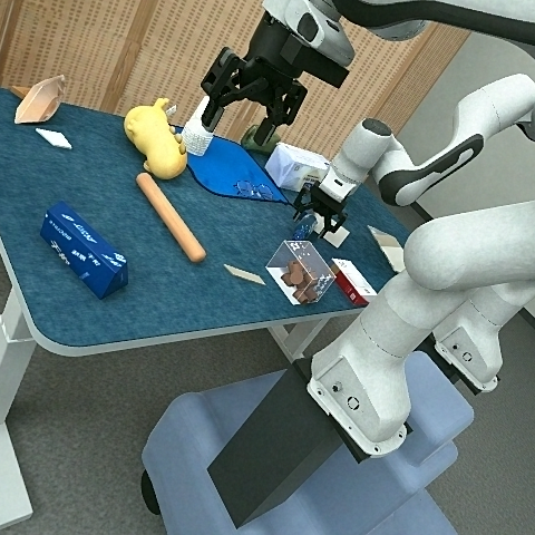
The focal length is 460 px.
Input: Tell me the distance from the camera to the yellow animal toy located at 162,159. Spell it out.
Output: one thousand one millimetres
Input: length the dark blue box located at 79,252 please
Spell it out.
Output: one hundred fifty-seven millimetres
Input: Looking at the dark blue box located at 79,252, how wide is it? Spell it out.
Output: sixty-four millimetres
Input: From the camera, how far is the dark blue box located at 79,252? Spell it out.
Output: six hundred eighty-four millimetres
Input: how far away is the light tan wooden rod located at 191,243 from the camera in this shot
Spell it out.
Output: eight hundred eighty-one millimetres
